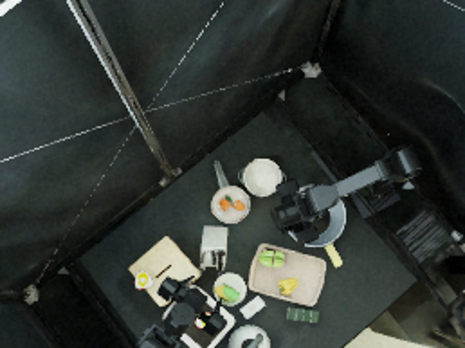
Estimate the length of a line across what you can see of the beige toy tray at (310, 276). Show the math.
Actual span ~ 23.1 cm
Edge pixels: (251, 265), (322, 284)
Apparent span = sqrt((322 - 251)**2 + (284 - 265)**2) = 73 px
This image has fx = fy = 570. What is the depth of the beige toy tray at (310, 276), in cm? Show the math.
Distance = focal length * actual span / apparent span = 570 * 23.1 / 73 = 180.4 cm
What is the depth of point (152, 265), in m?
1.652
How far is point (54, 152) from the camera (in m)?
1.062
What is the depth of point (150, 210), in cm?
179.5
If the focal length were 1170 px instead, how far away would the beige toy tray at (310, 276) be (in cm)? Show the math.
Distance = focal length * actual span / apparent span = 1170 * 23.1 / 73 = 370.2 cm
